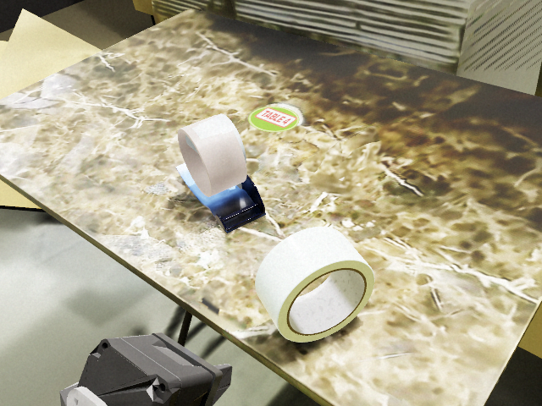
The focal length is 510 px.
Which lies at a shorter distance from the camera: the spot at pixel (x=292, y=298) or the spot at pixel (x=470, y=58)?
Going with the spot at pixel (x=292, y=298).

From the camera, how far is the tape roll at (x=355, y=288)?
I'd estimate 47.1 cm.

Measure the tape roll at (x=355, y=288) to the spot at pixel (x=470, y=58), straight line.
Best guess: 64.6 cm.

Could you estimate how far the spot at pixel (x=307, y=331) is from the camera?
Around 46.2 cm.

How far apart, point to point, are the spot at pixel (x=336, y=1) and the spot at pixel (x=417, y=20)?
Best guess: 16.3 cm.

How much distance separates the camera from the spot at pixel (x=290, y=317)?
46.8 cm, roughly.

Determine whether the spot at pixel (x=336, y=1) or the spot at pixel (x=227, y=216) is closer to the camera.
The spot at pixel (x=227, y=216), by the look of it.

Depth estimate for the spot at pixel (x=417, y=20), please.
90.2 cm or so.

